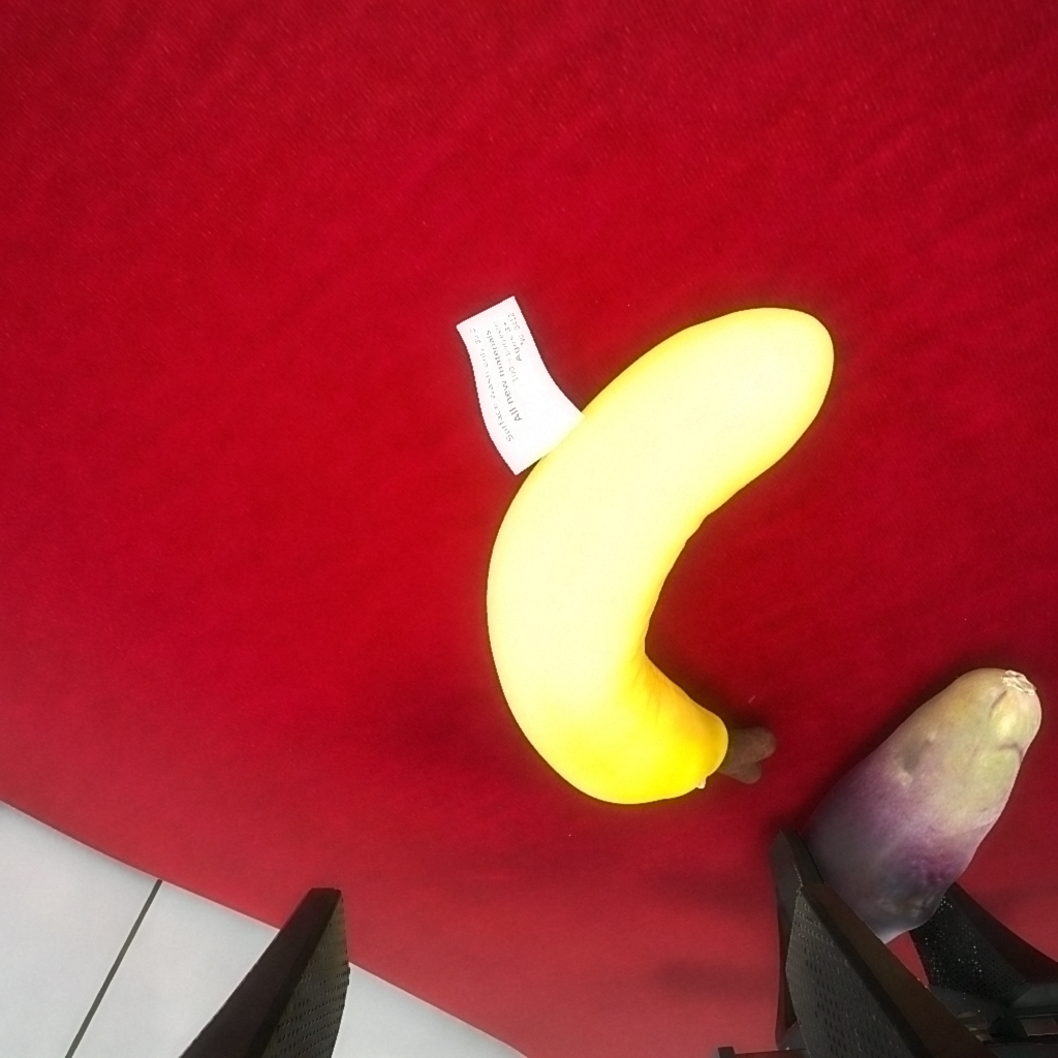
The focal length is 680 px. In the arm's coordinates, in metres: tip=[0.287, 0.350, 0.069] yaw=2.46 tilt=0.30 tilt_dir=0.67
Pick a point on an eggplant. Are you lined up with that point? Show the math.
Eggplant: pixel (914, 813)
Going straight down, the gripper lands at: (573, 646)
Error right in the image ≈ 0.123 m
Error up in the image ≈ -0.084 m
Image right, in the arm's axes = (cos(yaw), sin(yaw)) = (cos(2.46), sin(2.46)) = (-0.777, 0.630)
Image up, in the arm's axes = (-sin(yaw), cos(yaw)) = (-0.630, -0.777)
Move = error right · image right + error up · image up = 0.123 · (-0.777, 0.630) + (-0.084) · (-0.630, -0.777) = (-0.043, 0.143) m
New position = tip + move = (0.287, 0.350) + (-0.043, 0.143) = (0.244, 0.493) m
Distance to move = √((-0.043)² + 0.143²) = 0.149 m
Lined up (within 0.02 m)? 0.149 ≥ 0.02, so no
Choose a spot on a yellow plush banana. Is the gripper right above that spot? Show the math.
Yellow plush banana: pixel (554, 535)
Going straight down, the gripper lands at: (573, 646)
Error right in the image ≈ -0.006 m
Error up in the image ≈ 0.033 m
Image right, in the arm's axes = (cos(yaw), sin(yaw)) = (cos(2.46), sin(2.46)) = (-0.777, 0.630)
Image up, in the arm's axes = (-sin(yaw), cos(yaw)) = (-0.630, -0.777)
Move = error right · image right + error up · image up = -0.006 · (-0.777, 0.630) + 0.033 · (-0.630, -0.777) = (-0.016, -0.029) m
New position = tip + move = (0.287, 0.350) + (-0.016, -0.029) = (0.271, 0.321) m
Distance to move = √((-0.016)² + (-0.029)²) = 0.033 m
Lined up (within 0.02 m)? 0.033 ≥ 0.02, so no
